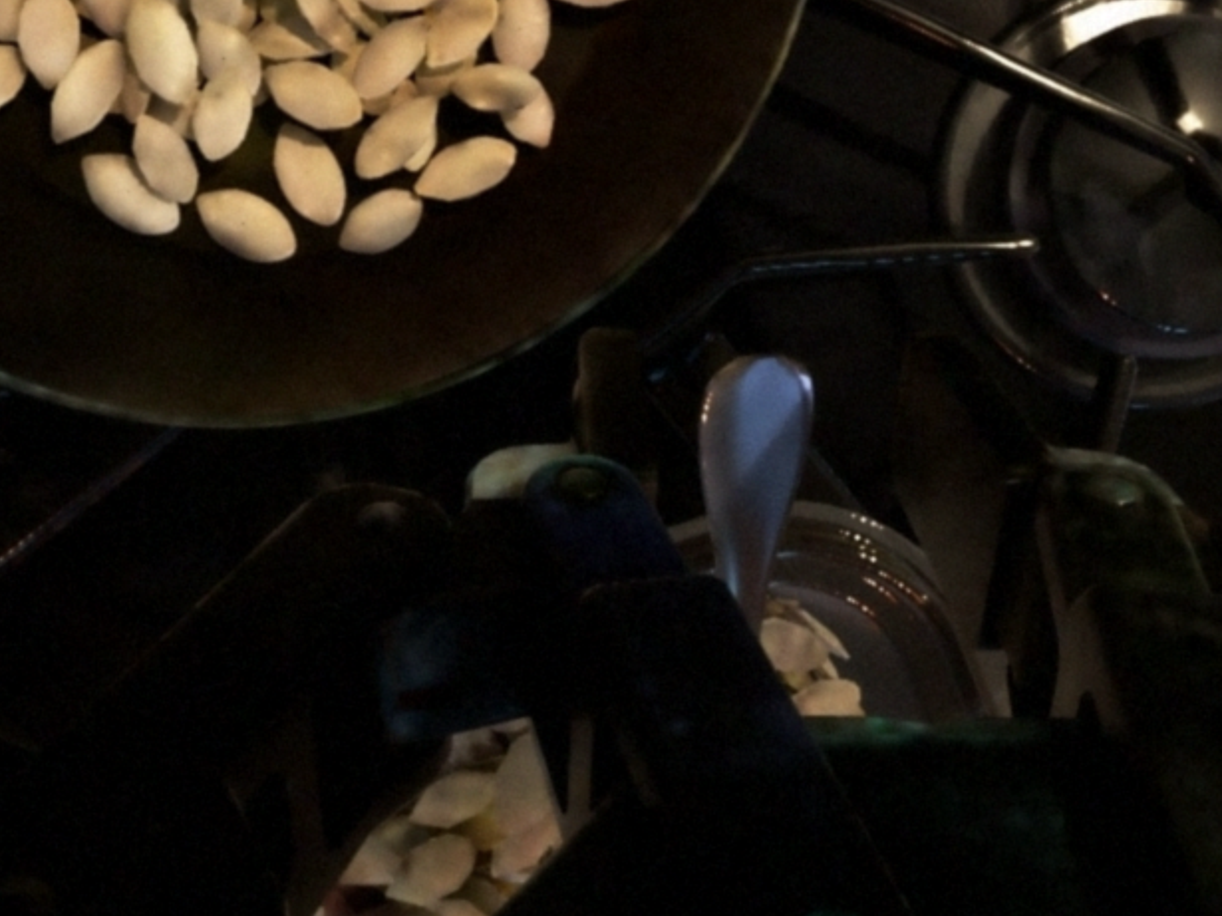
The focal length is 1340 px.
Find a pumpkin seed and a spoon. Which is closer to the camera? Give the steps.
Pumpkin seed: pixel (120, 193), depth ≈ 25.4 cm
Spoon: pixel (750, 416), depth ≈ 17.9 cm
Depths: 17.9 < 25.4
Closer to the camera: spoon
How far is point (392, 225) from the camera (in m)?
0.255
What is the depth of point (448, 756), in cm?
12.7
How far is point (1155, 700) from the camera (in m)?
0.090
